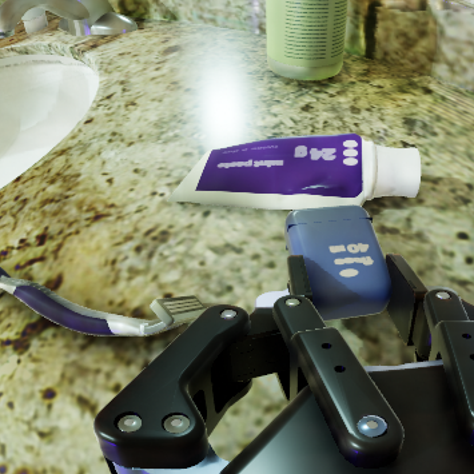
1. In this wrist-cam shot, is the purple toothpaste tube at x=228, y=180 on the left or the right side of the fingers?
left
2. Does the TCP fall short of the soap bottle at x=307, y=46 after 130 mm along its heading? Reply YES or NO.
YES
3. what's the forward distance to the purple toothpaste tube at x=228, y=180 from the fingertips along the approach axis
7.3 cm
